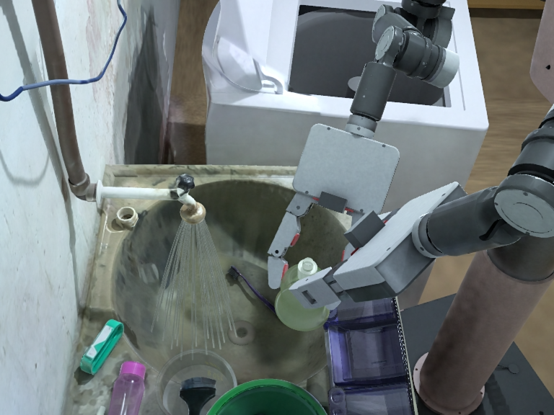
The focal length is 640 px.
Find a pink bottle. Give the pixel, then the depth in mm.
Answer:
(127, 393), 1031 mm

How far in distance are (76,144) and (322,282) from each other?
459 millimetres

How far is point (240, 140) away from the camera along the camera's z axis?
1603 mm

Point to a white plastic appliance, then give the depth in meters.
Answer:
(240, 32), 1.419 meters

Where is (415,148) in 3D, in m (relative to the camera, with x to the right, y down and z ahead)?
(0.337, -0.143, 1.567)

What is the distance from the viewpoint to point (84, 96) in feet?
3.91

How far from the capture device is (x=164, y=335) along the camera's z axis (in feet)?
4.48

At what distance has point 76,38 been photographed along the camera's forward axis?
44.11 inches

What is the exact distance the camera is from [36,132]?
2.923ft

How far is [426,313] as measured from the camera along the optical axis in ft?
6.15

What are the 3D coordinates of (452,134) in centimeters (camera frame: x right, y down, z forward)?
(41.5, -17.3, 152.0)

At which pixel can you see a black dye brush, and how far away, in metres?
(200,394), 1.055 metres

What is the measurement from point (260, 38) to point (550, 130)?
3.754ft

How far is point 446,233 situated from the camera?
1.927ft

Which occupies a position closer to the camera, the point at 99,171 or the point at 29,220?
the point at 29,220

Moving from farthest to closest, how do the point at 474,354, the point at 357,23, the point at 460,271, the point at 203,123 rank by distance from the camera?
the point at 203,123
the point at 460,271
the point at 357,23
the point at 474,354

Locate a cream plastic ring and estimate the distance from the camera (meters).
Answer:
(134,218), 1.303 meters

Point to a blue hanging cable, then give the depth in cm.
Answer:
[102,70], 87.7 cm

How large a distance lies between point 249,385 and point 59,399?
323mm

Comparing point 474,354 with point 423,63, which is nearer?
point 423,63

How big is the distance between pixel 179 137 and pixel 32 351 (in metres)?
1.83

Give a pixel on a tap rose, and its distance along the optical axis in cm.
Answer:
(188, 219), 111.2 cm

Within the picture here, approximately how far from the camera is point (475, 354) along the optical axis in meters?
1.46
